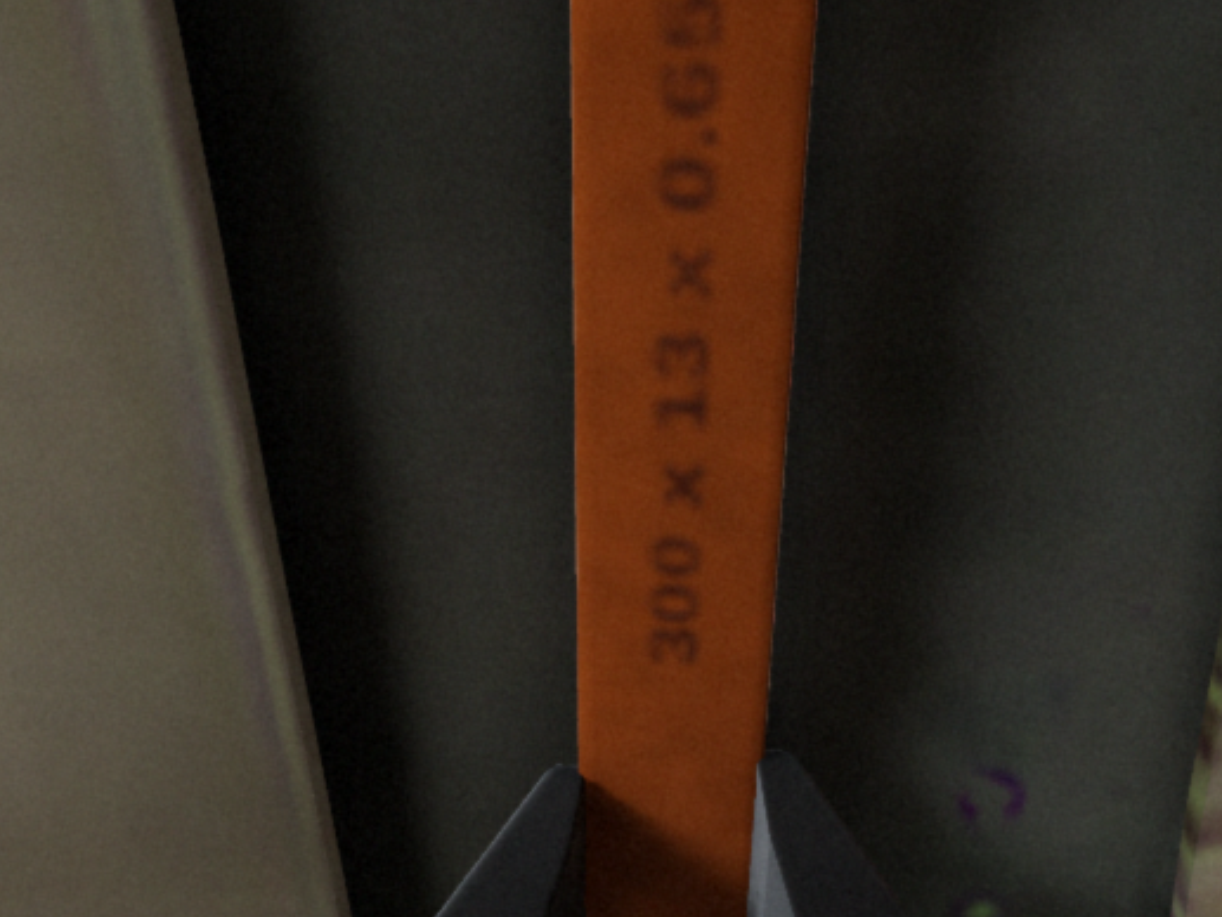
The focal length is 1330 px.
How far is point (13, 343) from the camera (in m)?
0.097
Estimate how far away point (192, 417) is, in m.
0.099
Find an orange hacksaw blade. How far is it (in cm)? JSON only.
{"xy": [693, 322], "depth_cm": 8.8}
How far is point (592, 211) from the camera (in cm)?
8.6
